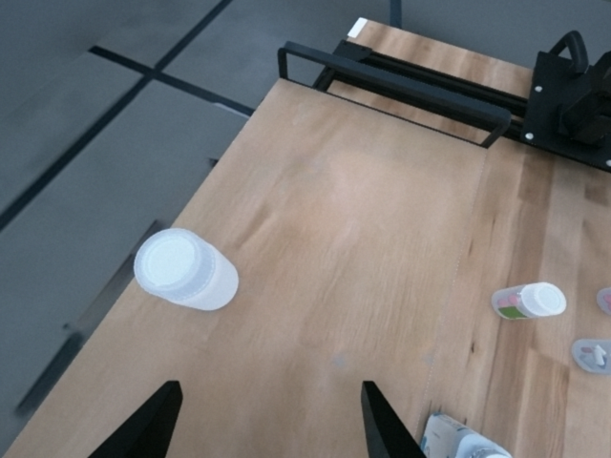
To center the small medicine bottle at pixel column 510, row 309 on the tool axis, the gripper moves 236 mm right and 104 mm down.
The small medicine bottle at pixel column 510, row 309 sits 305 mm from the gripper's fingertips.
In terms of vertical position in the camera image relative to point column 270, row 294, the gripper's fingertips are further down.
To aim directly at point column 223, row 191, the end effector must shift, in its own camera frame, up.
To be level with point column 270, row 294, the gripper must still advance 77 mm.
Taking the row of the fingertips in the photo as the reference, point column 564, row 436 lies below it.
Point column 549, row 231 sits 344 mm from the camera.
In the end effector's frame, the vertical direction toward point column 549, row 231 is down.
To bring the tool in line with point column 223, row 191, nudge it left.
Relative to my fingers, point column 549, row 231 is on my right.
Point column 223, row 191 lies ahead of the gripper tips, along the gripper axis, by 131 mm.
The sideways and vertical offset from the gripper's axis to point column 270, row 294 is 11 mm left and 18 mm down.
